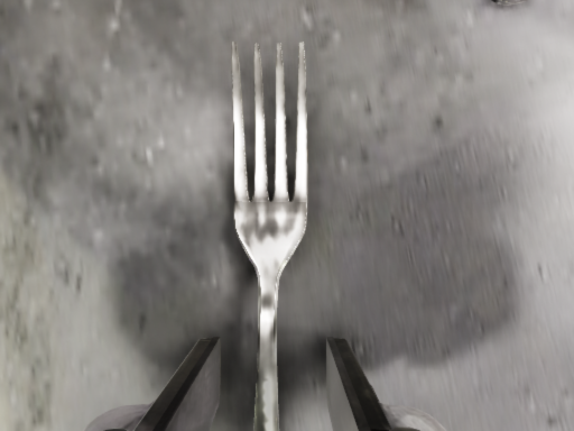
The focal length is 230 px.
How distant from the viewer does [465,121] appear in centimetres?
8.2

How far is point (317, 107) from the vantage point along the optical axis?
0.271ft

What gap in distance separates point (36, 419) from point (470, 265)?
16.1 centimetres

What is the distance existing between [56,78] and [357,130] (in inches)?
4.37

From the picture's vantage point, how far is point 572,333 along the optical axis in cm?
8.0

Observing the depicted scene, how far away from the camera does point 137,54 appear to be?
0.274 ft

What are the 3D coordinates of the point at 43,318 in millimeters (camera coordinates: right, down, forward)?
(-86, 36, 80)

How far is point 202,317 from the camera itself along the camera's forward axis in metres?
0.080

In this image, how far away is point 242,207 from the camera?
0.079 metres

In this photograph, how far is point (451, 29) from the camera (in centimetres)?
8.4

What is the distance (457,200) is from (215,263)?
3.51 inches

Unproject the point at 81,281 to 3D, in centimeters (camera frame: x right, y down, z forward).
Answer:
(-7.3, 2.3, 8.1)

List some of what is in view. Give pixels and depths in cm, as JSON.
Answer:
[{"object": "silver fork", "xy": [280, 218], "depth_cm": 7.9}]

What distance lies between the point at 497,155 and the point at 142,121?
5.05 inches

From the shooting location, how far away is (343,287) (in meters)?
0.081
